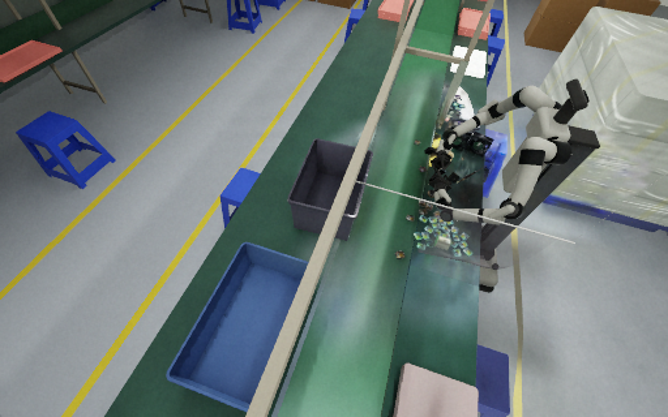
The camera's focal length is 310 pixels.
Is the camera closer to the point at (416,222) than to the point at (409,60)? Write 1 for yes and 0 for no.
1

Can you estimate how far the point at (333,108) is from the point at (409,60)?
~0.98 meters

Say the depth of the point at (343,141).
~1.96 meters

